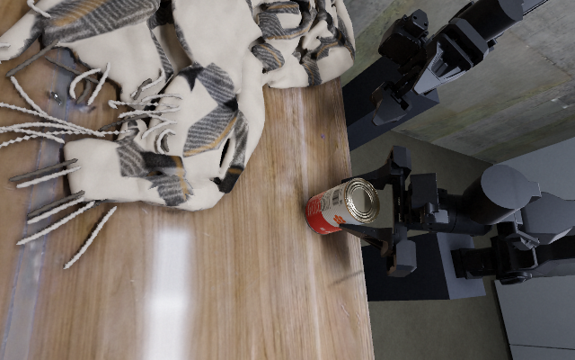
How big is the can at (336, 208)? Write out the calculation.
Physical size ≈ 11.8 cm
Endpoints: (305, 219), (377, 195)
Apparent size = √((377 - 305)² + (219 - 195)²) = 76 px
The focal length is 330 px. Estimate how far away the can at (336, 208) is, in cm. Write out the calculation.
Distance = focal length × physical size / apparent size = 330 × 11.8 / 76 = 51.2 cm
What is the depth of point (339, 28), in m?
0.725
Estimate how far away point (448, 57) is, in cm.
42.7
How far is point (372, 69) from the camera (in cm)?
95.6
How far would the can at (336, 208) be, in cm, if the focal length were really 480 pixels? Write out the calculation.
Distance = focal length × physical size / apparent size = 480 × 11.8 / 76 = 74.5 cm
